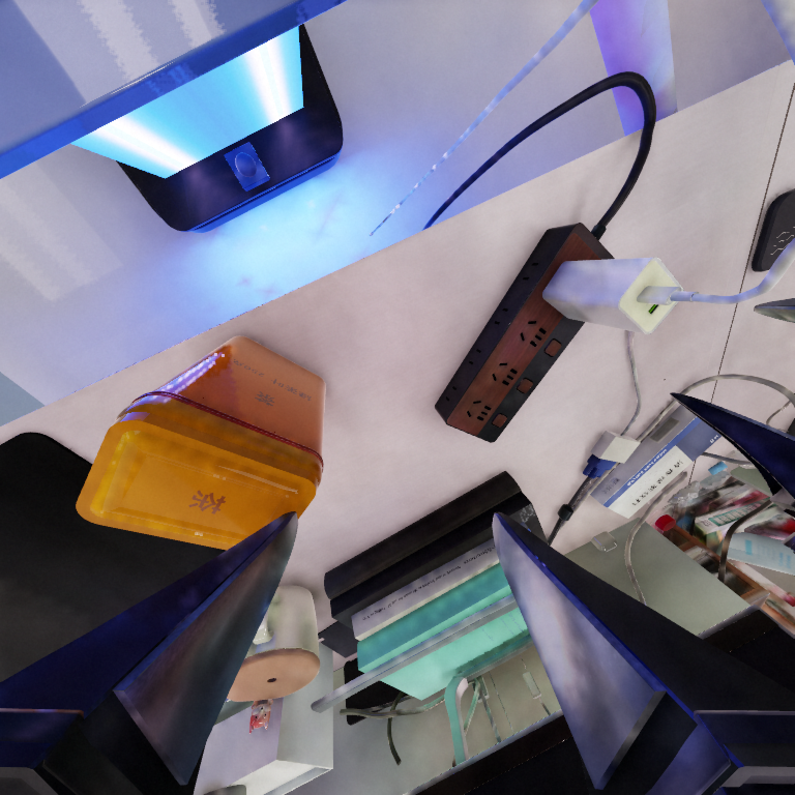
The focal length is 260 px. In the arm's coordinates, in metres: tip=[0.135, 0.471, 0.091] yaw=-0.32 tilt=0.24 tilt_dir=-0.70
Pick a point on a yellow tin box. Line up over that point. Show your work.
Yellow tin box: at (256, 391)
Spot straight below the gripper: (361, 384)
Error right in the image ≈ -0.066 m
Error up in the image ≈ 0.034 m, ignoring height (the point only appears below the landing spot because of the viewpoint)
Image right, in the arm's axes = (cos(yaw), sin(yaw)) = (cos(-0.32), sin(-0.32)) = (0.949, -0.315)
Image up, in the arm's axes = (-sin(yaw), cos(yaw)) = (0.315, 0.949)
Move = error right × image right + error up × image up = -0.066 × (0.949, -0.315) + 0.034 × (0.315, 0.949) = (-0.052, 0.053) m
Goal = tip + move = (0.135, 0.471) + (-0.052, 0.053) = (0.083, 0.524) m
Distance to move = √((-0.052)² + 0.053²) = 0.074 m
Lined up already (within 0.02 m)? 0.074 ≥ 0.02, so no
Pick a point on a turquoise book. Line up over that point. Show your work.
Turquoise book: at (473, 597)
Spot straight below the gripper: (361, 384)
Error right in the image ≈ 0.103 m
Error up in the image ≈ -0.235 m
Image right, in the arm's axes = (cos(yaw), sin(yaw)) = (cos(-0.32), sin(-0.32)) = (0.949, -0.315)
Image up, in the arm's axes = (-sin(yaw), cos(yaw)) = (0.315, 0.949)
Move = error right × image right + error up × image up = 0.103 × (0.949, -0.315) + (-0.235) × (0.315, 0.949) = (0.024, -0.255) m
Goal = tip + move = (0.135, 0.471) + (0.024, -0.255) = (0.159, 0.216) m
Distance to move = √(0.024² + (-0.255)²) = 0.256 m
Lined up already (within 0.02 m)? 0.256 ≥ 0.02, so no
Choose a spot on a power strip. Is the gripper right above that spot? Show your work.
Power strip: at (530, 342)
Spot straight below the gripper: (361, 384)
Error right in the image ≈ 0.156 m
Error up in the image ≈ 0.038 m
Image right, in the arm's axes = (cos(yaw), sin(yaw)) = (cos(-0.32), sin(-0.32)) = (0.949, -0.315)
Image up, in the arm's axes = (-sin(yaw), cos(yaw)) = (0.315, 0.949)
Move = error right × image right + error up × image up = 0.156 × (0.949, -0.315) + 0.038 × (0.315, 0.949) = (0.160, -0.013) m
Goal = tip + move = (0.135, 0.471) + (0.160, -0.013) = (0.295, 0.458) m
Distance to move = √(0.160² + (-0.013)²) = 0.161 m
Lined up (within 0.02 m)? 0.161 ≥ 0.02, so no
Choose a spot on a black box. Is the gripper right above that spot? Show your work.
Black box: at (498, 484)
Spot straight below the gripper: (361, 384)
Error right in the image ≈ 0.164 m
Error up in the image ≈ -0.149 m
Image right, in the arm's axes = (cos(yaw), sin(yaw)) = (cos(-0.32), sin(-0.32)) = (0.949, -0.315)
Image up, in the arm's axes = (-sin(yaw), cos(yaw)) = (0.315, 0.949)
Move = error right × image right + error up × image up = 0.164 × (0.949, -0.315) + (-0.149) × (0.315, 0.949) = (0.109, -0.193) m
Goal = tip + move = (0.135, 0.471) + (0.109, -0.193) = (0.244, 0.278) m
Distance to move = √(0.109² + (-0.193)²) = 0.222 m
Lined up (within 0.02 m)? 0.222 ≥ 0.02, so no
